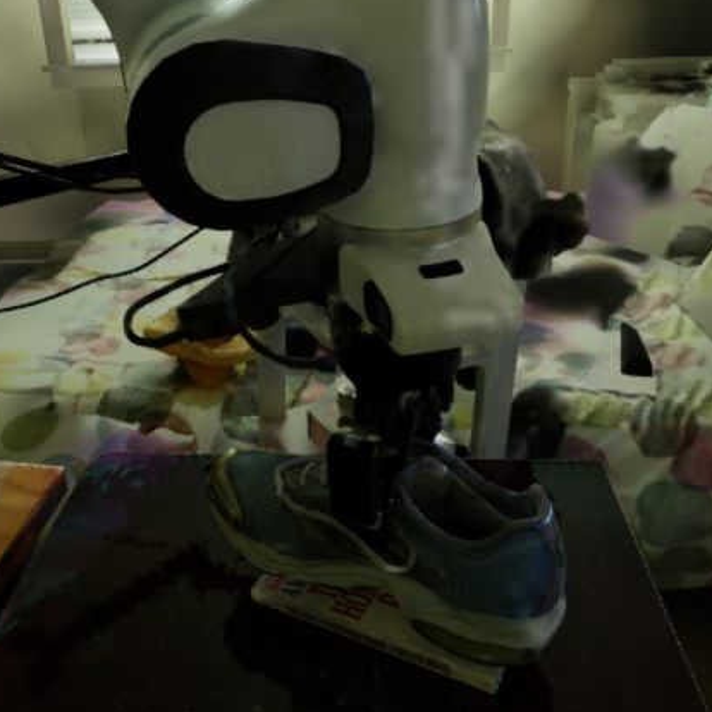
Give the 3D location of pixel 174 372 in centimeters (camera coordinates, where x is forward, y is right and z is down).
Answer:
(173.0, -39.8, 3.5)

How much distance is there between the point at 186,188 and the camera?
34.5 cm

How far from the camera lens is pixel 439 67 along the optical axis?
35.4 cm

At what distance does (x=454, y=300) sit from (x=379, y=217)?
55 millimetres

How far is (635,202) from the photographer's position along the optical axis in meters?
2.262

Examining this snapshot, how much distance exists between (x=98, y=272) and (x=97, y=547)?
1751 millimetres

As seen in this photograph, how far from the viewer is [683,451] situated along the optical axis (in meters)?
1.487

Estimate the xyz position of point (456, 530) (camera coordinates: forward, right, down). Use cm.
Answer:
(57.1, 6.8, 12.0)

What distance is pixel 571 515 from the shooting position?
0.694m

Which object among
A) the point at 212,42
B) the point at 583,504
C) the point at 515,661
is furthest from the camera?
the point at 583,504

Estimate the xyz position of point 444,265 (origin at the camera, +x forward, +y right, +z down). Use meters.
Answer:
(0.389, 0.042, -0.044)

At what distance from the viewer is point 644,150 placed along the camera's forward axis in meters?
2.267

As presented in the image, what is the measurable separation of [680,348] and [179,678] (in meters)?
1.495

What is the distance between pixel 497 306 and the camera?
37.8 centimetres

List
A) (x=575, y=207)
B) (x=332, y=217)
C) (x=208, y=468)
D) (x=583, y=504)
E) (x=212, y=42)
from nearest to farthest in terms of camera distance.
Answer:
1. (x=212, y=42)
2. (x=332, y=217)
3. (x=208, y=468)
4. (x=583, y=504)
5. (x=575, y=207)

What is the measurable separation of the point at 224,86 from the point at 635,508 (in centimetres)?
132.1

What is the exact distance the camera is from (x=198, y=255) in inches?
92.26

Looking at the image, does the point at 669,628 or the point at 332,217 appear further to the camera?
the point at 669,628

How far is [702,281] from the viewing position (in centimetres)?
172.8

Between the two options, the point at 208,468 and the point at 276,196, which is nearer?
the point at 276,196

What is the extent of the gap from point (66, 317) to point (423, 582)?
5.421 ft

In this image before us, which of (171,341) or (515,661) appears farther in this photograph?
(515,661)

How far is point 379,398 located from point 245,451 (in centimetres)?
19.4
